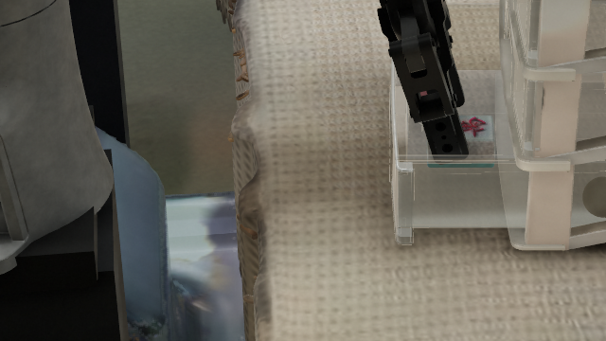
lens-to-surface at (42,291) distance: 1161 mm
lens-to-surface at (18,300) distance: 1163 mm
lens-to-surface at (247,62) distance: 1373 mm
